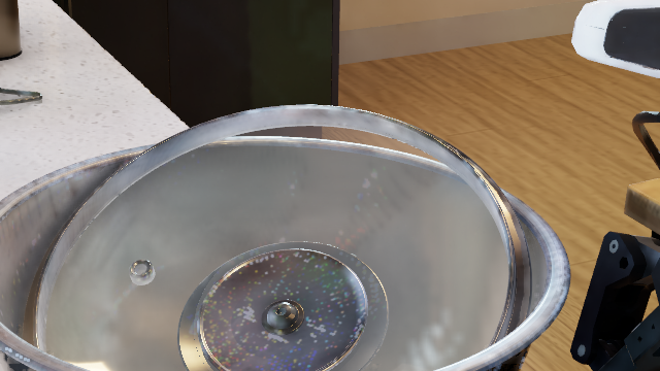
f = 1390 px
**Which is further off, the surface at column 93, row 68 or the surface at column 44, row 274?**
The surface at column 93, row 68

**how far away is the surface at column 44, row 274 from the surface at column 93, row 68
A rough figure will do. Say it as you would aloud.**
Forty-one centimetres

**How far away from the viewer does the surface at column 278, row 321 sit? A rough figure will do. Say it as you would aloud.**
Forty-eight centimetres

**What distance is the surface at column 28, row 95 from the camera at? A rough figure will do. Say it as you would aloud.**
Eighty-two centimetres

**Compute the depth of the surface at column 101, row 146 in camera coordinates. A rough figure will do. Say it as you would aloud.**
Seventy-five centimetres

